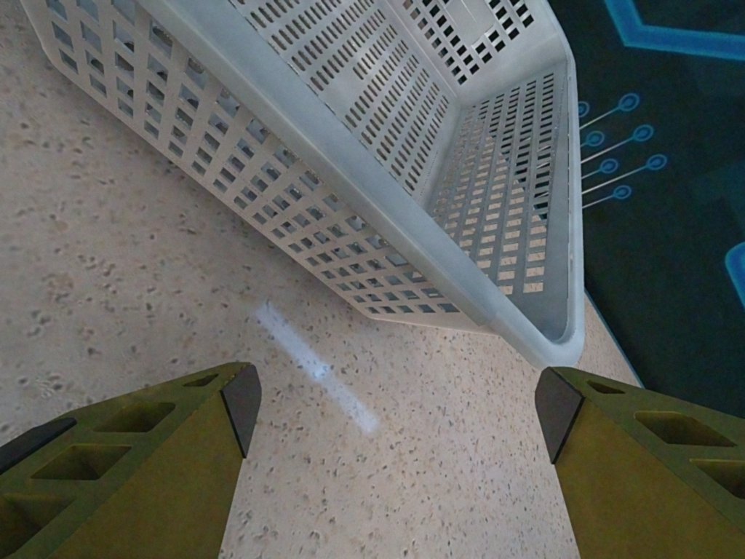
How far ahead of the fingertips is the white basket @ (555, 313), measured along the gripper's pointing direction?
2.4 inches

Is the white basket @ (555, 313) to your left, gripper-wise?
No

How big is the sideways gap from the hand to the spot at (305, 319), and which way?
1.7 inches to the left

